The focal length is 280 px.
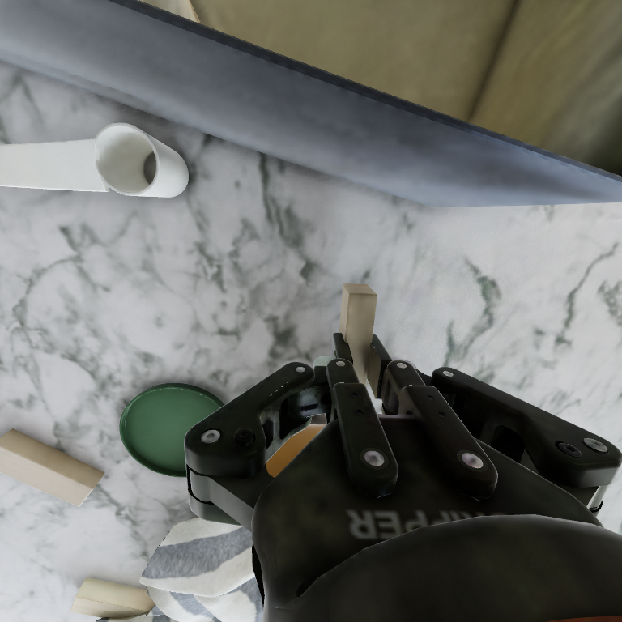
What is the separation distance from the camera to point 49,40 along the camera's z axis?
8.4 cm

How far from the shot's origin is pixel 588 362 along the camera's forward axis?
220 millimetres

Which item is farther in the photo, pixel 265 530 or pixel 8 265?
pixel 8 265

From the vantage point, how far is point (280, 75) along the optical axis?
0.196 ft

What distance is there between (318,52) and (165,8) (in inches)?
3.01

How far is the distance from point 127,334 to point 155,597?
0.721 ft

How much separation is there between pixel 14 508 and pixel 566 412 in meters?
0.477

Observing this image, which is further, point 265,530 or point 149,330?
point 149,330

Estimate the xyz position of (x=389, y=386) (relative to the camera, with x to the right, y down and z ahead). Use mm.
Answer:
(36, 35, 127)

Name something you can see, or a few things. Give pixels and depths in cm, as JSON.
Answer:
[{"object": "scoop", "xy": [66, 166], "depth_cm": 12.6}, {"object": "wooden block", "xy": [355, 312], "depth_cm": 14.8}]

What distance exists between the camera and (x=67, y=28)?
0.070 m

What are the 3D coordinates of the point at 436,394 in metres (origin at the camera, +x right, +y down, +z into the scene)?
(0.044, 0.030, 0.099)

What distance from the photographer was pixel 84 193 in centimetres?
16.5

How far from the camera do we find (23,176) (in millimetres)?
127

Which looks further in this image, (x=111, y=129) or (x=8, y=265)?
(x=8, y=265)

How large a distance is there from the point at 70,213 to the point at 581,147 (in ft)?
0.805

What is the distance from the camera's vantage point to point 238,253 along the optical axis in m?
0.181

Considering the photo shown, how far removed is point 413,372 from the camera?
12.1 centimetres
